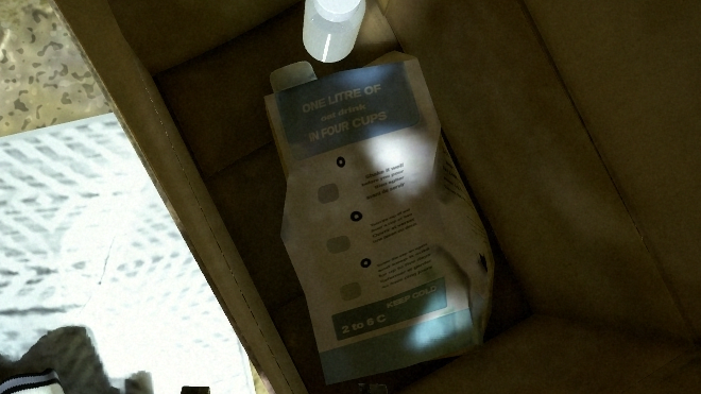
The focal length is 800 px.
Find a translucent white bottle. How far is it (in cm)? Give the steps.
Location: (317, 32)
Edge pixels: (303, 18), (358, 31)
Span in pixels = √((358 − 303)² + (31 − 18)²) = 57 px
Real span ≈ 3.2 cm
Distance = focal length × real span / span in pixels = 800 × 3.2 / 57 = 44.9 cm
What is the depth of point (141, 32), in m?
0.425
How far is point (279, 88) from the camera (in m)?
0.458
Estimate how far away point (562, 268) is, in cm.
42.3
